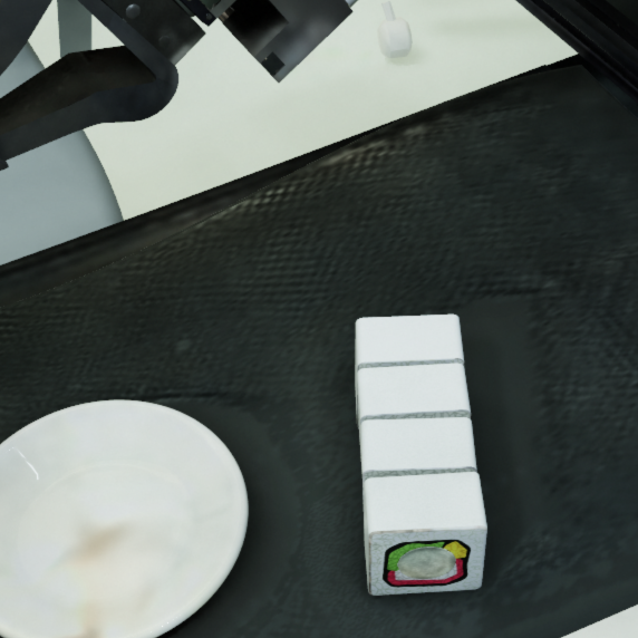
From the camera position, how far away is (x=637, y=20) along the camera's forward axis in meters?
0.655

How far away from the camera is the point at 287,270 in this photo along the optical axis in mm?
549

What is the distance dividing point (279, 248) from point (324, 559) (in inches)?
6.02

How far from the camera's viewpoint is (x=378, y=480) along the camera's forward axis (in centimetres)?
42.7

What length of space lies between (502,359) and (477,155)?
0.396ft

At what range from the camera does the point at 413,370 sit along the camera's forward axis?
457 millimetres

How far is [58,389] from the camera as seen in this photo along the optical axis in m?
0.510

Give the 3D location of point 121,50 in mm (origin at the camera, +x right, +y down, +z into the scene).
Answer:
(-48, -65, 324)

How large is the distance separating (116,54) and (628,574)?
0.243 m

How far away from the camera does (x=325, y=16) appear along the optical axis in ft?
0.935

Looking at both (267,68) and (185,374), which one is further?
(185,374)

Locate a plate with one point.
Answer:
(80, 485)

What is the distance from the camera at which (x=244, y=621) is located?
1.438 ft

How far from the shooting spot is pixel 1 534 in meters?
0.460

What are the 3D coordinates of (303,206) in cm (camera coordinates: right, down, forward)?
(-0.6, -4.8, 57.4)

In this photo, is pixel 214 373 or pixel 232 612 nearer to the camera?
pixel 232 612

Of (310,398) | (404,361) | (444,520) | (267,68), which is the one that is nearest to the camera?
(267,68)

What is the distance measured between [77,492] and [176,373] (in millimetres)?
64
